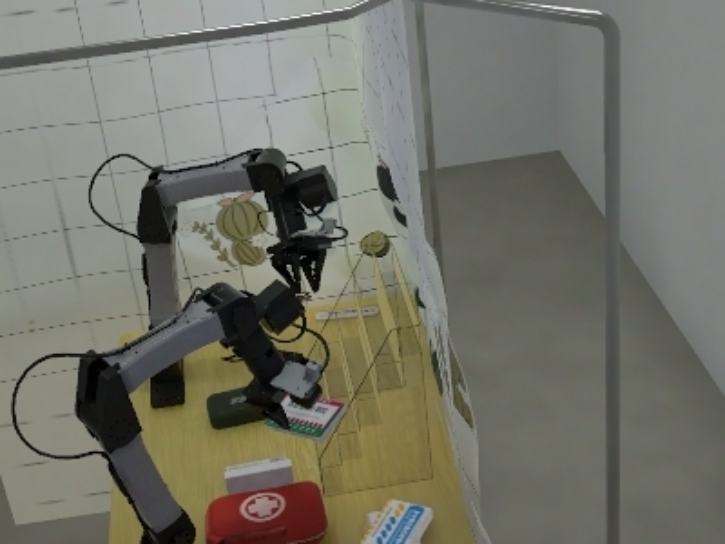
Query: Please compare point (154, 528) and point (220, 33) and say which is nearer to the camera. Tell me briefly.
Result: Point (220, 33) is closer to the camera.
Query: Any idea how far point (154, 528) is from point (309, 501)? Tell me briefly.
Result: The distance is about 1.0ft.
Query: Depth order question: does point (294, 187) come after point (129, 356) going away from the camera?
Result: Yes.
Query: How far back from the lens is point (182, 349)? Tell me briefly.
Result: Approximately 6.4ft.
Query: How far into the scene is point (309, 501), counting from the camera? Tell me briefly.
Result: Point (309, 501) sits about 7.4ft away.
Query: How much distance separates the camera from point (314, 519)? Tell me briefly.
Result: Its depth is about 7.2ft.
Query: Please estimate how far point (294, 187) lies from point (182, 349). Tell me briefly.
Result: About 1.9ft, straight-line.
